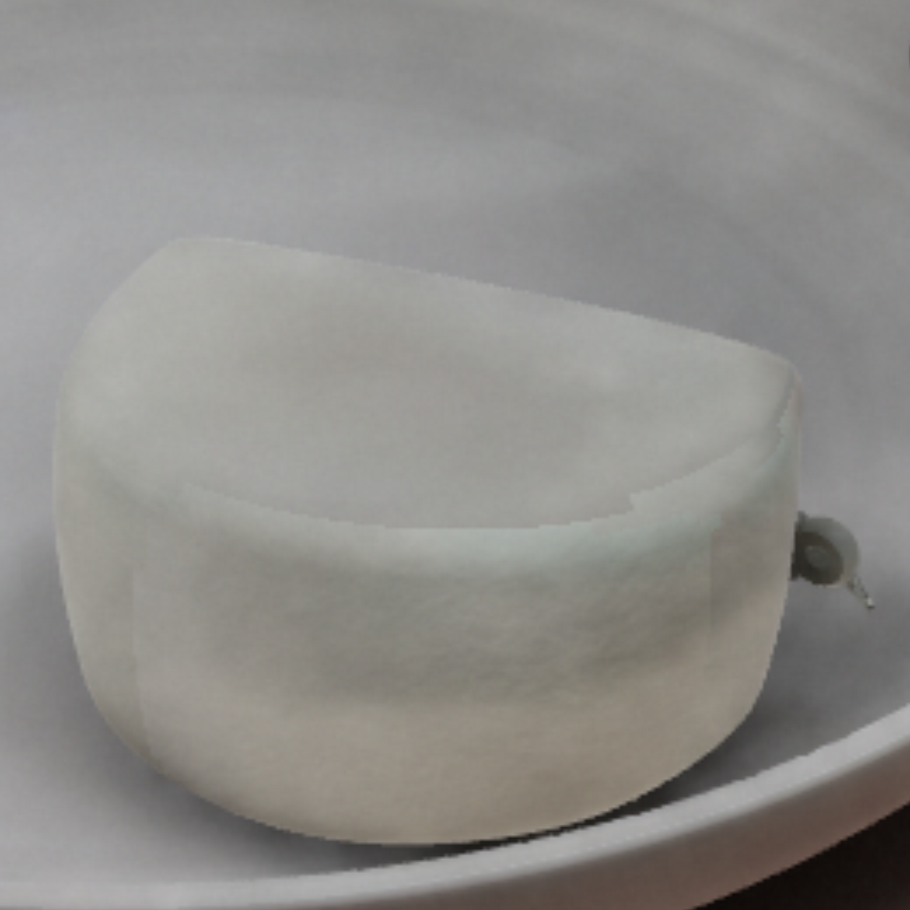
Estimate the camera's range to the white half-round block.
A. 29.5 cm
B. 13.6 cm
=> A. 29.5 cm
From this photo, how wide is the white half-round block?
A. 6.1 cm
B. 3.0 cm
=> A. 6.1 cm
